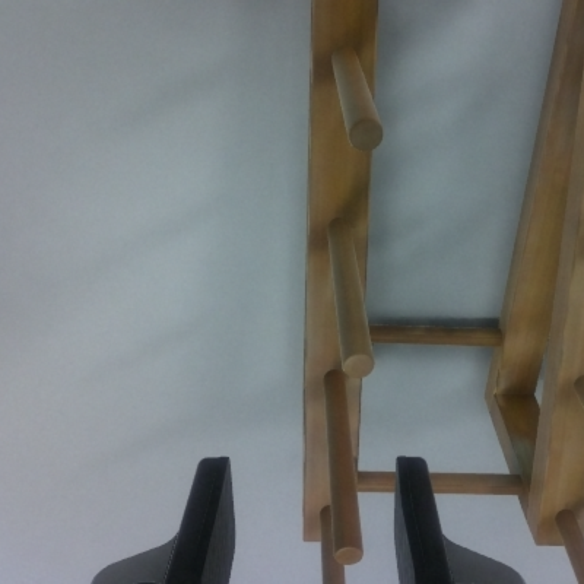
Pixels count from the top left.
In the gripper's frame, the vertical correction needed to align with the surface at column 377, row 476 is 89 mm down.
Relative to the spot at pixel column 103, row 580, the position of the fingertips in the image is higher.
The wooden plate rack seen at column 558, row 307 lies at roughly 260 mm from the camera.
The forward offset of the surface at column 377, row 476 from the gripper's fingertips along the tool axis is 127 mm.
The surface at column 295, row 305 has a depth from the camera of 335 mm.
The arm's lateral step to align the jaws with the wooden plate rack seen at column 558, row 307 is 93 mm right.
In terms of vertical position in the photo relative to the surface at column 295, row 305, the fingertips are further down.
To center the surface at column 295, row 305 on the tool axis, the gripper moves 12 mm left and 33 mm down.
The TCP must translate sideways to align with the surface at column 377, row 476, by 26 mm right.
